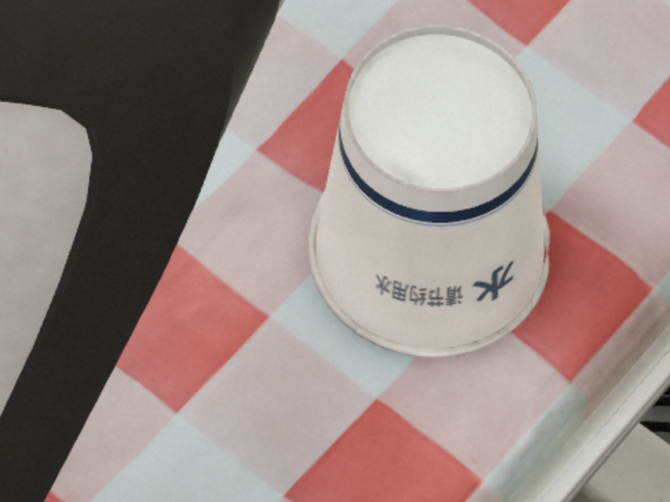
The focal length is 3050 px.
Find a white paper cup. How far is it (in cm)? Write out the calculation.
Pixel: (451, 105)
Edge pixels: (323, 191), (540, 191)
Size in the image = 540 − 323 = 217 px
Actual size ≈ 6.3 cm
Depth = focal length × actual size / size in the image = 3050 × 6.3 / 217 = 88.5 cm
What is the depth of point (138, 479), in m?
0.86
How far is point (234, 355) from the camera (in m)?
0.89
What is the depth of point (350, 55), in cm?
93.7
